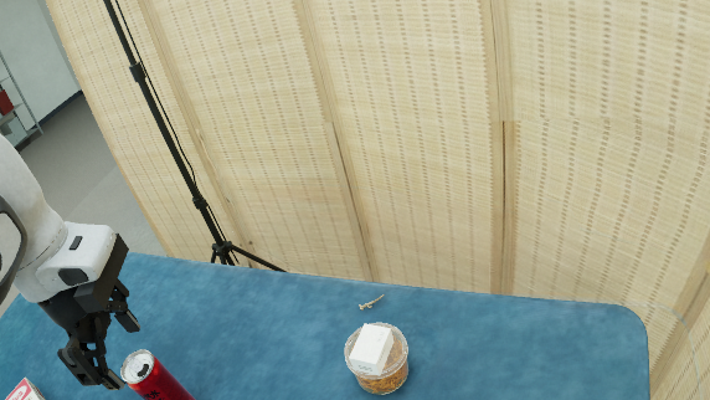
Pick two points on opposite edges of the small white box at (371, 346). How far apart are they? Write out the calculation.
True size: about 6.2 cm
Opposite edges: (362, 371), (380, 326)
Size in the image = sqrt((380 - 362)^2 + (371 - 326)^2) = 48 px
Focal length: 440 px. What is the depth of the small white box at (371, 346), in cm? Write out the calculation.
Depth = focal length * true size / size in the image = 440 * 6.2 / 48 = 56.8 cm
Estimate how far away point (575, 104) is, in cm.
73.7
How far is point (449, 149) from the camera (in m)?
1.059
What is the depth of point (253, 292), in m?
0.806
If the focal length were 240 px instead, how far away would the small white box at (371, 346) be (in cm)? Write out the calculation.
Depth = focal length * true size / size in the image = 240 * 6.2 / 48 = 31.0 cm
